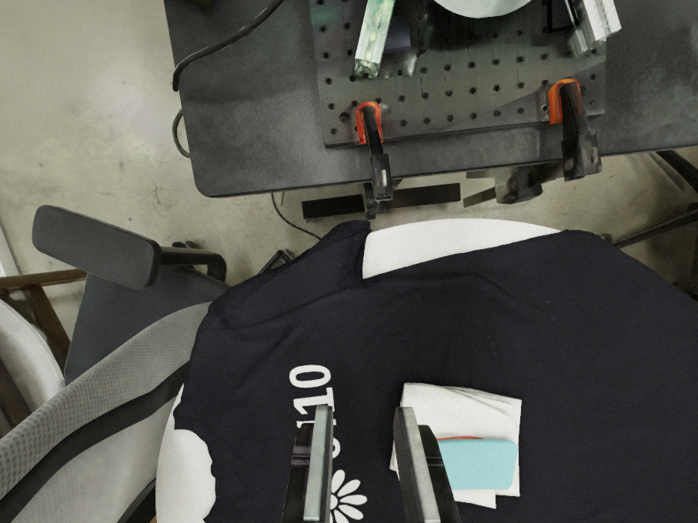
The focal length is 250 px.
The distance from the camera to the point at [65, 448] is 224 millimeters.
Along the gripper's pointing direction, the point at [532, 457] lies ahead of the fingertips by 113 millimeters.
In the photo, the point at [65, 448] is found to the left of the gripper.
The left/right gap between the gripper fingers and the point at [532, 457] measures 261 millimeters to the right.
